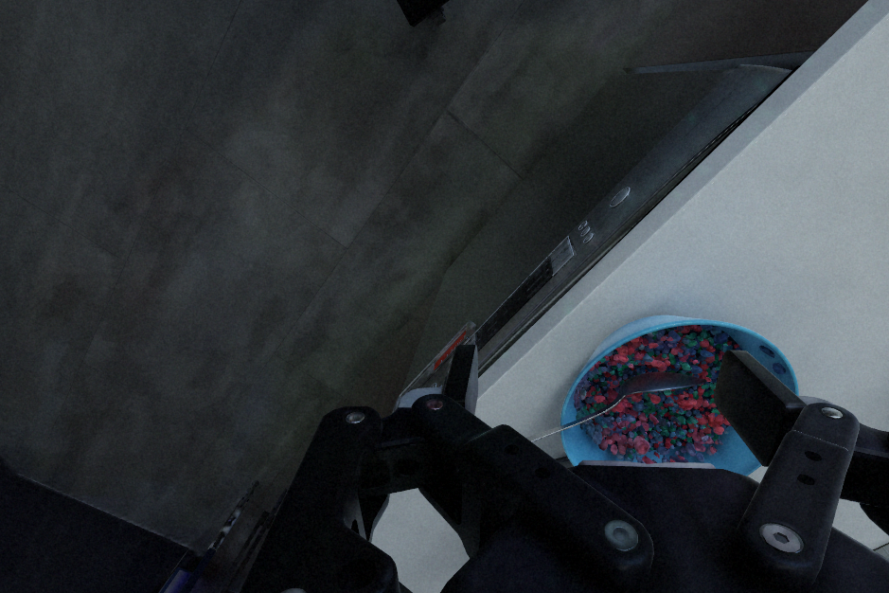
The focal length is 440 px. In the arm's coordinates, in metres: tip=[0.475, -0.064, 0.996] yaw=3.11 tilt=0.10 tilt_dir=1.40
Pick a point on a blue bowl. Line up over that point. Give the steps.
Blue bowl: at (738, 332)
Going straight down, the gripper lands at: (530, 123)
Gap right in the picture ≈ 0.131 m
Gap up in the picture ≈ -0.061 m
Picture right, in the arm's axes = (cos(yaw), sin(yaw)) = (cos(3.11), sin(3.11)) = (-1.000, 0.032)
Picture up, in the arm's axes = (-sin(yaw), cos(yaw)) = (-0.032, -1.000)
Move = gap right × picture right + gap up × picture up = 0.131 × (-1.000, 0.032) + (-0.061) × (-0.032, -1.000) = (-0.129, 0.065) m
New position = tip + move = (0.475, -0.064) + (-0.129, 0.065) = (0.346, 0.001) m
Distance to move = √((-0.129)² + 0.065²) = 0.144 m
Already lined up (within 0.02 m)? 0.144 ≥ 0.02, so no
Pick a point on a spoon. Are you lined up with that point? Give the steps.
Spoon: at (643, 384)
Going straight down, the gripper lands at: (530, 123)
Gap right in the picture ≈ 0.068 m
Gap up in the picture ≈ -0.101 m
Picture right, in the arm's axes = (cos(yaw), sin(yaw)) = (cos(3.11), sin(3.11)) = (-1.000, 0.032)
Picture up, in the arm's axes = (-sin(yaw), cos(yaw)) = (-0.032, -1.000)
Move = gap right × picture right + gap up × picture up = 0.068 × (-1.000, 0.032) + (-0.101) × (-0.032, -1.000) = (-0.065, 0.103) m
New position = tip + move = (0.475, -0.064) + (-0.065, 0.103) = (0.410, 0.039) m
Distance to move = √((-0.065)² + 0.103²) = 0.122 m
Lined up (within 0.02 m)? 0.122 ≥ 0.02, so no
